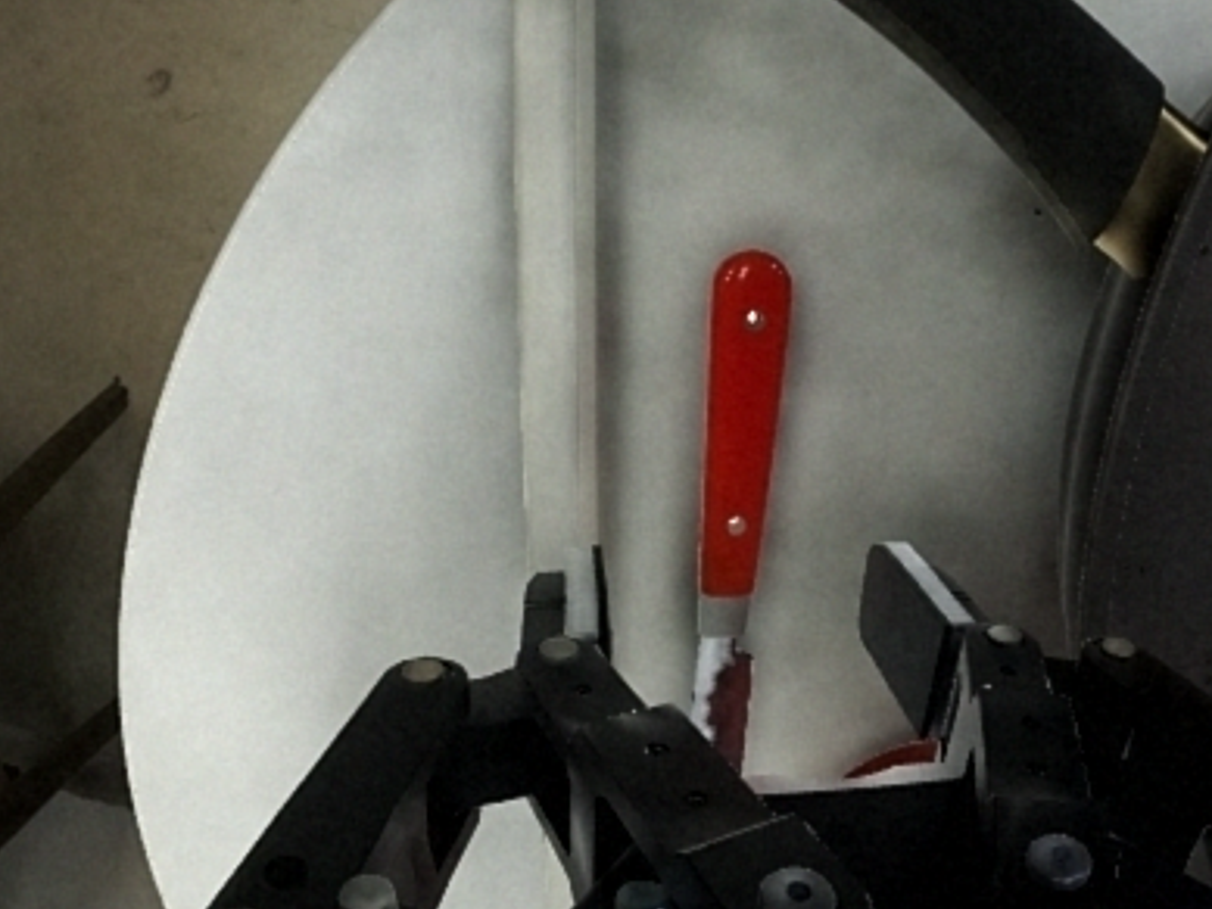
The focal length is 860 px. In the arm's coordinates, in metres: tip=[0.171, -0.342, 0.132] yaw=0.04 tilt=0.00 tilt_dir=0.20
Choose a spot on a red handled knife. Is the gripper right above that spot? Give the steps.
Red handled knife: pixel (724, 549)
Where the gripper would land: (697, 493)
Error right in the picture ≈ 0.006 m
Error up in the picture ≈ -0.012 m
Picture right, in the arm's axes = (cos(yaw), sin(yaw)) = (cos(0.04), sin(0.04)) = (0.999, 0.040)
Picture up, in the arm's axes = (-sin(yaw), cos(yaw)) = (-0.040, 0.999)
Move = error right × picture right + error up × picture up = 0.006 × (0.999, 0.040) + (-0.012) × (-0.040, 0.999) = (0.006, -0.012) m
New position = tip + move = (0.171, -0.342) + (0.006, -0.012) = (0.177, -0.354) m
Distance to move = √(0.006² + (-0.012)²) = 0.013 m
Lined up (within 0.02 m)? 0.013 < 0.02, so yes
